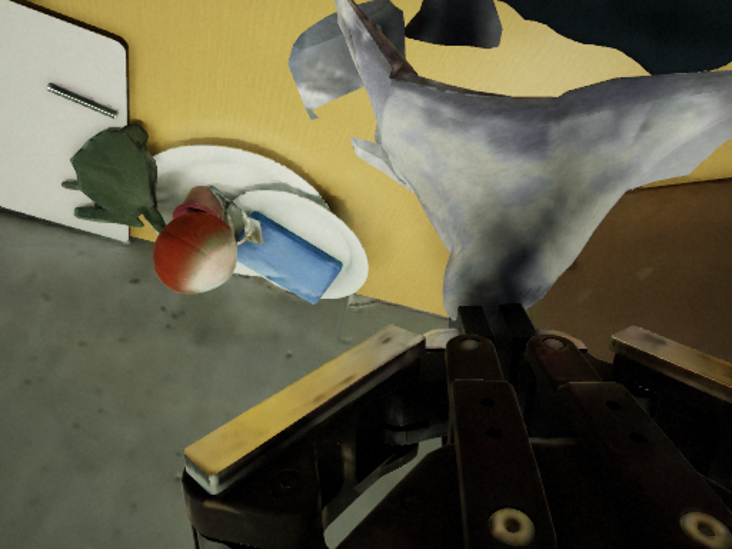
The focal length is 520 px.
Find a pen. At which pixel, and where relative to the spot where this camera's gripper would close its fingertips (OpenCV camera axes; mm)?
(59, 92), offset (-306, -173, 283)

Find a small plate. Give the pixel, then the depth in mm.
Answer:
[315, 222], 560 mm

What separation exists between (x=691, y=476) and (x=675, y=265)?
423 millimetres

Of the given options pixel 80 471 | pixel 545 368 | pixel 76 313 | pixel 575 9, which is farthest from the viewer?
pixel 76 313

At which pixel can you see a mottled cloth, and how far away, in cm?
(471, 172), 13.8 cm

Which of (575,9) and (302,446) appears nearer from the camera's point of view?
(302,446)

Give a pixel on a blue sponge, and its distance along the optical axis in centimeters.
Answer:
(296, 276), 60.6 centimeters

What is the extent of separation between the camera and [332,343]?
0.67m

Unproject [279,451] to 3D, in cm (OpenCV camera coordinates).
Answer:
(-1.5, 3.1, 8.9)

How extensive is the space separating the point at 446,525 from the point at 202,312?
23.53 inches

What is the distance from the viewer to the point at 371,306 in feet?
2.34

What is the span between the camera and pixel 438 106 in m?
0.14

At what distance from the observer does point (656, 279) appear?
438 mm

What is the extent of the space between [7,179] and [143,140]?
203 millimetres

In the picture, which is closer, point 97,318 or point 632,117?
point 632,117

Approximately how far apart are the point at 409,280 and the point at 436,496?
0.59m

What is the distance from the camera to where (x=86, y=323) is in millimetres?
587

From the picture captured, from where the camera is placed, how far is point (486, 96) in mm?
134

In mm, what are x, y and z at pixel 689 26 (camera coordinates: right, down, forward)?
(190, -145, 302)

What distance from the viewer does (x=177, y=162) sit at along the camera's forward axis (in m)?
0.51

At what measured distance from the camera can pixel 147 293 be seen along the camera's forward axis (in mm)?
627
